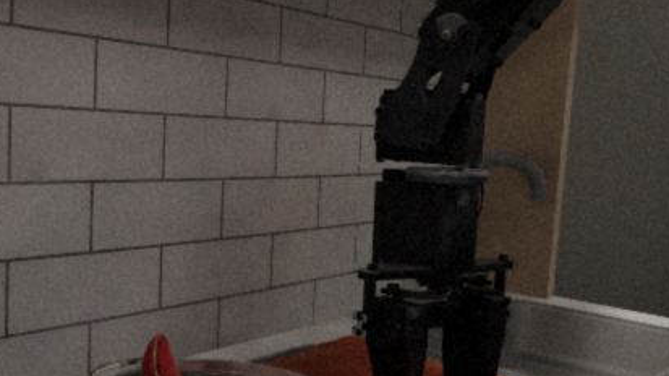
the tap spout at pixel (517, 162) depth from viewpoint (cm) = 73.9
the spot at (483, 290) depth from viewpoint (cm) = 42.7
the spot at (423, 355) depth from viewpoint (cm) = 39.2
the spot at (303, 188) depth from viewpoint (cm) = 60.5
the spot at (483, 89) depth from viewpoint (cm) = 42.2
the spot at (104, 36) depth from viewpoint (cm) = 45.5
